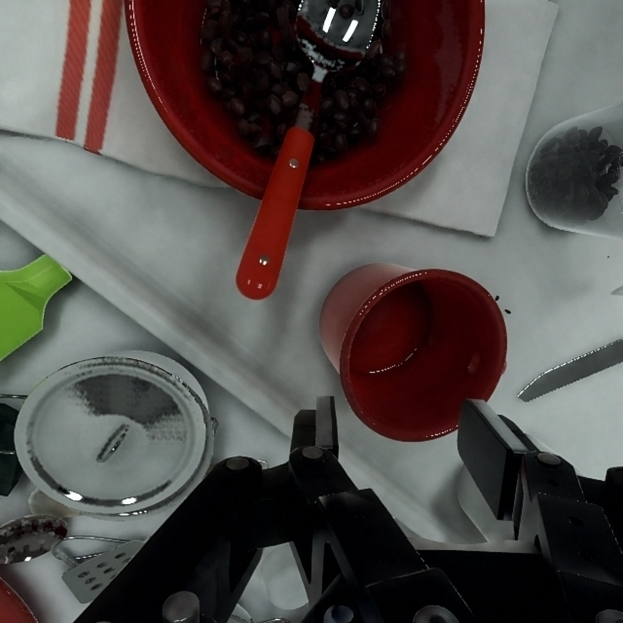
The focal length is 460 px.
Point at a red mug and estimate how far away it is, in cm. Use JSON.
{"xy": [439, 347], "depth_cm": 29.6}
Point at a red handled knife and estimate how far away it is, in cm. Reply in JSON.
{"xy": [547, 379], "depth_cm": 34.3}
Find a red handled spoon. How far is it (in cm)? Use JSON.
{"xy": [346, 36], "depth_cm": 24.8}
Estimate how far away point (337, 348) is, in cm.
24.6
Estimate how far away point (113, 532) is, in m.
0.312
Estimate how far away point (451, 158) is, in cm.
28.7
